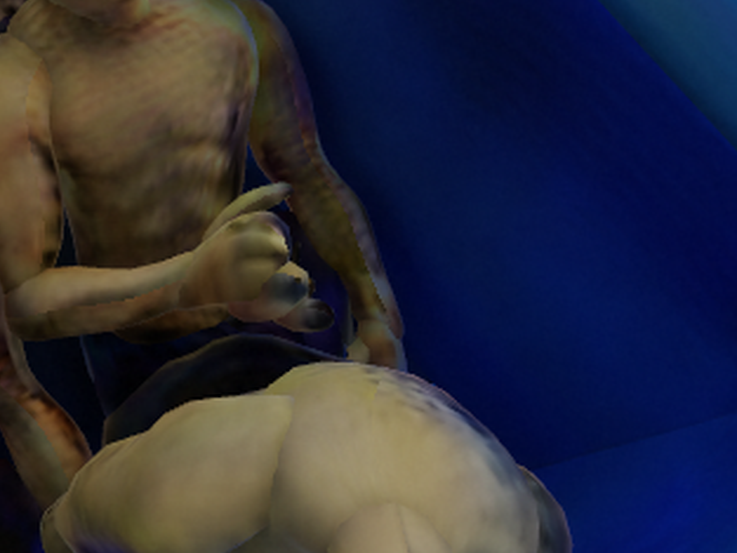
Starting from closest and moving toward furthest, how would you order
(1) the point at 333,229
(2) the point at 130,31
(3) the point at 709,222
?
(3) the point at 709,222 → (2) the point at 130,31 → (1) the point at 333,229

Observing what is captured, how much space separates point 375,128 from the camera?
9.27 inches

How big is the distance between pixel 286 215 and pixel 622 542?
11.1 centimetres

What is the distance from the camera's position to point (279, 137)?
0.239 metres

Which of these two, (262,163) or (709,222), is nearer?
(709,222)

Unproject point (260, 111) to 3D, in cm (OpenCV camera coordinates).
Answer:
(-2.4, -3.6, 23.8)

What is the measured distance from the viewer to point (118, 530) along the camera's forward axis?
0.143 metres

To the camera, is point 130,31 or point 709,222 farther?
point 130,31

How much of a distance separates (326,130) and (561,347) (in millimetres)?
74

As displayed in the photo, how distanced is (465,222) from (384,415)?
9.4cm

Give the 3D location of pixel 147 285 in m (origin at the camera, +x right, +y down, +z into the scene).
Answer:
(-0.042, 0.002, 0.200)

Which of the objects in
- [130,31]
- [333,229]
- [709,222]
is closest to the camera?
[709,222]

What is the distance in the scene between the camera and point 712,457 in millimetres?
189

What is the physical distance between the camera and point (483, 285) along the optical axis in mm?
239

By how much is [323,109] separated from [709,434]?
0.110 metres

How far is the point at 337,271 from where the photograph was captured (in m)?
0.246

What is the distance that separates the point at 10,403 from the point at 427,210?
97 millimetres

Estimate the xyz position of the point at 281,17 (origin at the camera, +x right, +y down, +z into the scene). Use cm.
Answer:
(-1.9, -5.6, 23.8)

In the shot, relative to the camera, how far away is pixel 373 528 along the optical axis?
0.132m

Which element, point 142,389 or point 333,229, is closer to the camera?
point 142,389

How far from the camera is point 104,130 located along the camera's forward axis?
8.25 inches

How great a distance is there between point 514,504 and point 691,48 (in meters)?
0.076

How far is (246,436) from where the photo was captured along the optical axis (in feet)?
0.456
